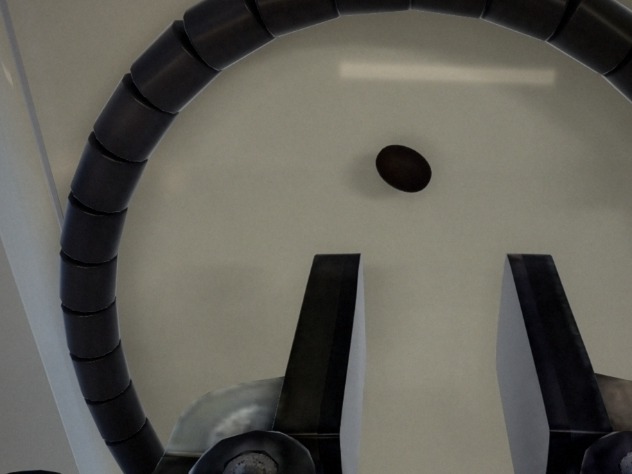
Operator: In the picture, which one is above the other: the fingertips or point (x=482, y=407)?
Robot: the fingertips
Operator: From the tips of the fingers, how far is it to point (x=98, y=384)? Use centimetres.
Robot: 7.8
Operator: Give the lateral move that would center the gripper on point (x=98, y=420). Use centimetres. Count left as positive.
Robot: +7.0
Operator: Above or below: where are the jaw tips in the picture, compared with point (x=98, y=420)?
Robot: above
